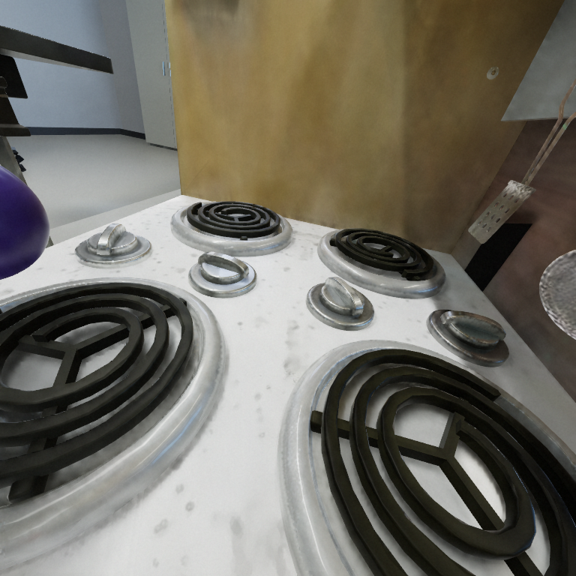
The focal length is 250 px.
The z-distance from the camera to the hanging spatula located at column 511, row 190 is 16.3 centimetres.
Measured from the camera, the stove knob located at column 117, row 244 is 19.5 centimetres away.
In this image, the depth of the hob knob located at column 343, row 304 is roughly 17.5 centimetres.
